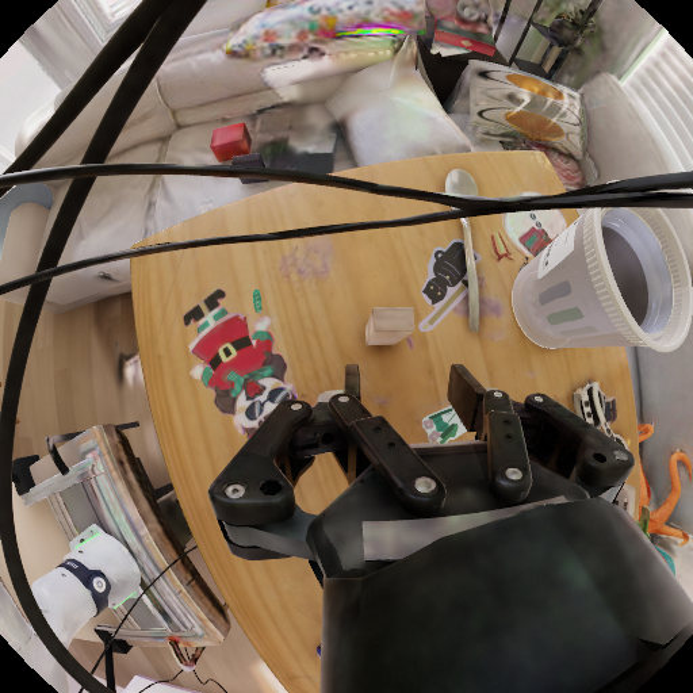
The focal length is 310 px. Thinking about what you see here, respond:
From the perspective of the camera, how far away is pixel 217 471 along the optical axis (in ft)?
0.803

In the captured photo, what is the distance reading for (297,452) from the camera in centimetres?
11.7

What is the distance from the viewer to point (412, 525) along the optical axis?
0.062 metres

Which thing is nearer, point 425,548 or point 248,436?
point 425,548

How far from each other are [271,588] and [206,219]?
0.369m

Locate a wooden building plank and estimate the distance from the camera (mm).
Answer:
(381, 318), 182 mm

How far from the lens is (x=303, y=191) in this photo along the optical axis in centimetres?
27.2

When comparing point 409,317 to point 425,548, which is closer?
point 425,548

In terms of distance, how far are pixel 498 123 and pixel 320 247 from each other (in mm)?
1008

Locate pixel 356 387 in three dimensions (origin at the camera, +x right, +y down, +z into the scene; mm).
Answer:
(5, 18, 137)

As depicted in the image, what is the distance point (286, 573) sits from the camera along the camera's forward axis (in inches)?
9.23

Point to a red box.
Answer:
[233,145]

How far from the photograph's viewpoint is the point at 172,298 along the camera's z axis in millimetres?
261

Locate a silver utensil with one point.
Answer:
(471, 274)

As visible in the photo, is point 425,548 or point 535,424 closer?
point 425,548

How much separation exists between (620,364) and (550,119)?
101.9 centimetres

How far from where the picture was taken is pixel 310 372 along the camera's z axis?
254mm

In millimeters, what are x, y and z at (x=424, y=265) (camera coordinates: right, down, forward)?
(69, -72, 264)

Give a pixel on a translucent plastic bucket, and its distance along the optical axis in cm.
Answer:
[567,297], 17.0 cm

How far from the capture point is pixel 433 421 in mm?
250

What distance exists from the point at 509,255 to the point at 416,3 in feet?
3.720

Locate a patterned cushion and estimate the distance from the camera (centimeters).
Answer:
[523, 110], 71.6 centimeters
